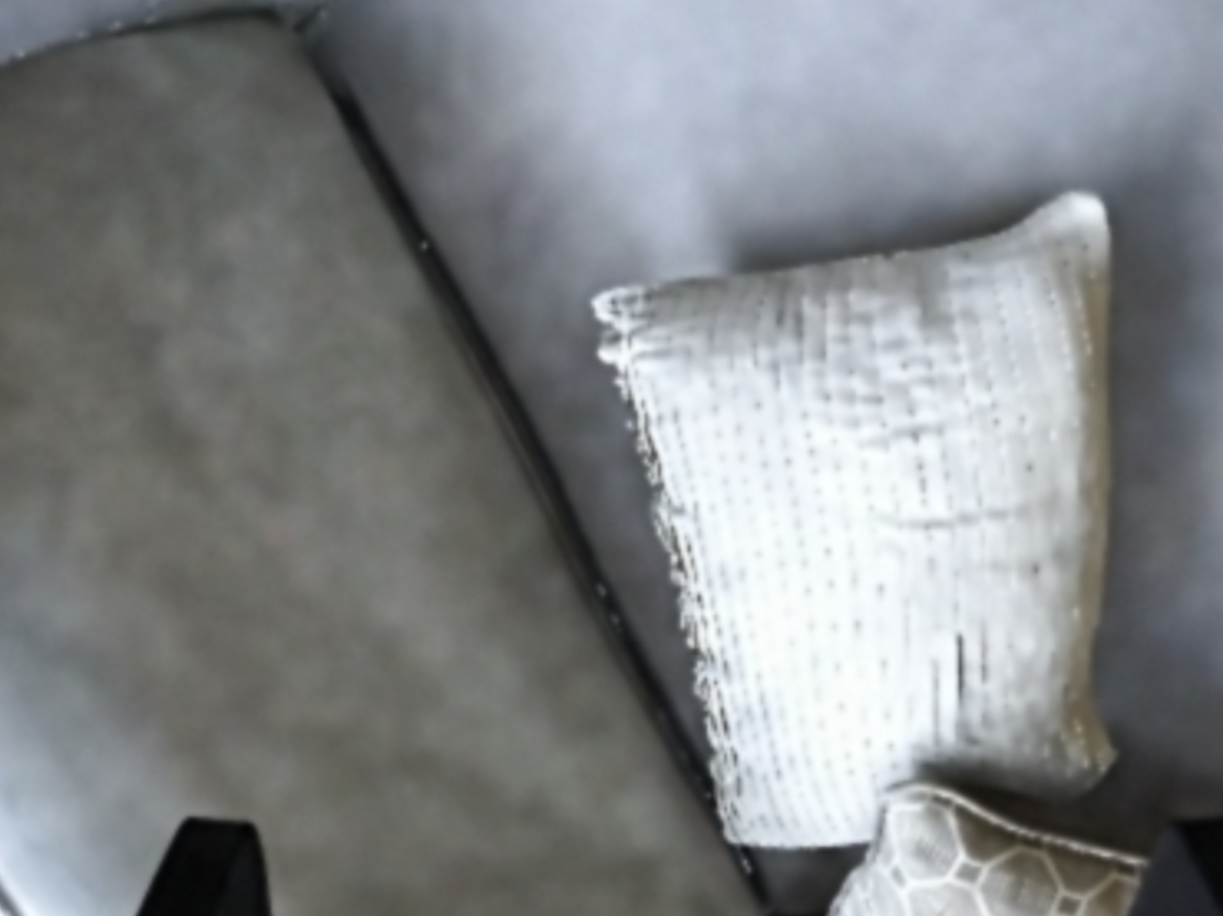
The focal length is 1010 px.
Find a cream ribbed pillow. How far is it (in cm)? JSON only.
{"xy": [900, 500], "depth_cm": 46.7}
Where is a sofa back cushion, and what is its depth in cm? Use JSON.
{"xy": [299, 600], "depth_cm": 55.2}
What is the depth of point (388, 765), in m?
0.583
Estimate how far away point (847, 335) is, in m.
0.465
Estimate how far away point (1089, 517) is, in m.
0.479
